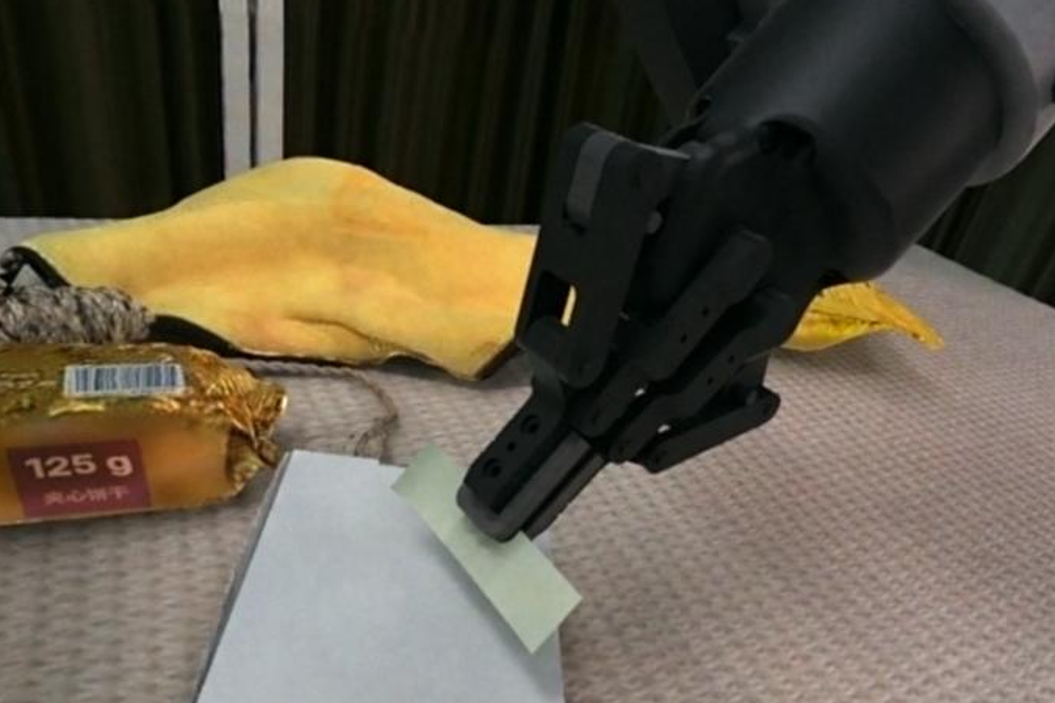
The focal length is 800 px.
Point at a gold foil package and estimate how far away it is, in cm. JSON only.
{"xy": [36, 434], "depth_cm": 26.7}
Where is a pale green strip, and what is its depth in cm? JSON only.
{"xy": [522, 591], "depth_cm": 21.1}
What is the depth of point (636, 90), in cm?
88.6
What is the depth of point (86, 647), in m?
0.25
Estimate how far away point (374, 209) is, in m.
0.48
